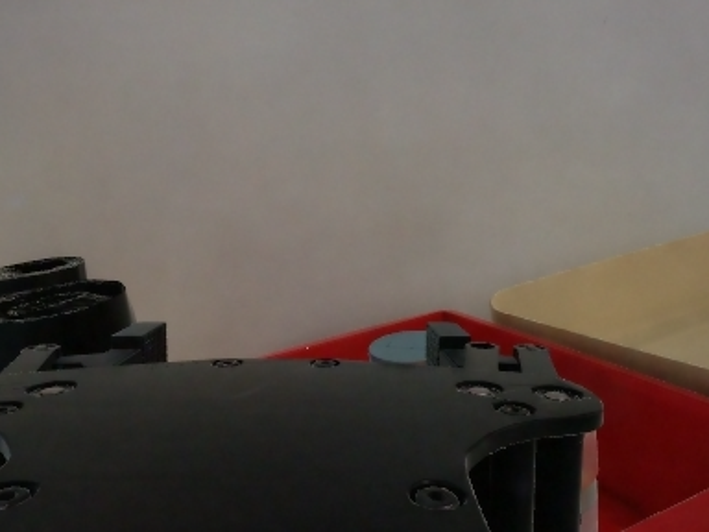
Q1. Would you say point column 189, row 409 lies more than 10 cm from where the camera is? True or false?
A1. false

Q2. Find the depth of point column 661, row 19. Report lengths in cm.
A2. 49.8 cm

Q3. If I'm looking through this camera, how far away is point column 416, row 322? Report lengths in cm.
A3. 38.6 cm

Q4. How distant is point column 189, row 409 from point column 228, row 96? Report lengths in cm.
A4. 32.6 cm

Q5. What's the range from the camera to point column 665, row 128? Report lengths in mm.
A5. 521 mm

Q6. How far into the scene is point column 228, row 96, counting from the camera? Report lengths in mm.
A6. 353 mm

